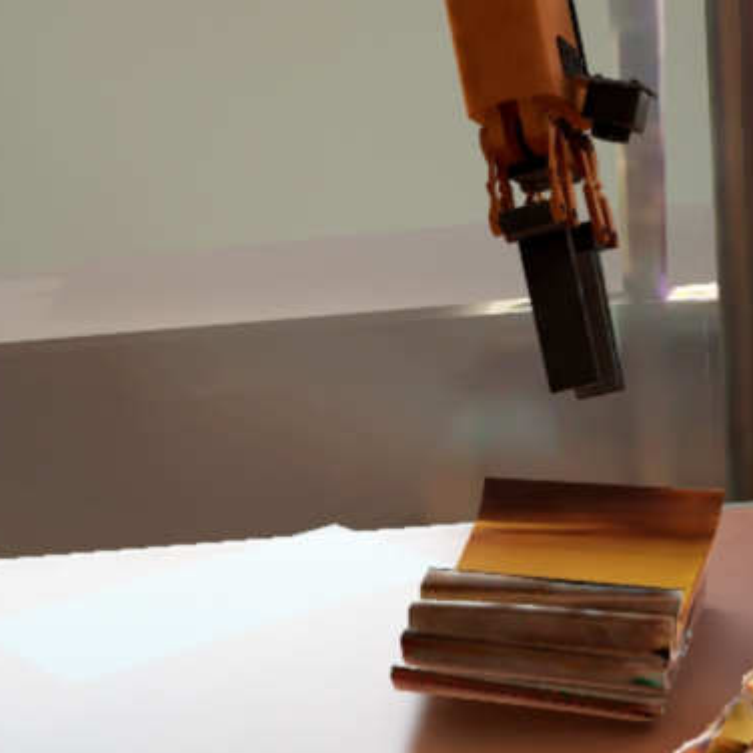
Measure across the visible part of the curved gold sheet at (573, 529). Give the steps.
Actual size ~ 10.3 cm
Opposite edges: (481, 508), (704, 560)
Size in the image = sqrt((704 - 481)**2 + (560 - 508)**2) = 229 px
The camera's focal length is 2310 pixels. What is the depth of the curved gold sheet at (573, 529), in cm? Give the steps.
Distance = focal length * actual size / size in the image = 2310 * 10.3 / 229 = 103.9 cm
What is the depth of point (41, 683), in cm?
100.5
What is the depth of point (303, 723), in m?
0.929
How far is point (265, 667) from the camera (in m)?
0.998
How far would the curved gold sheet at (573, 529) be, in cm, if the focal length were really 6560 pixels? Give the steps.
Distance = focal length * actual size / size in the image = 6560 * 10.3 / 229 = 295.1 cm
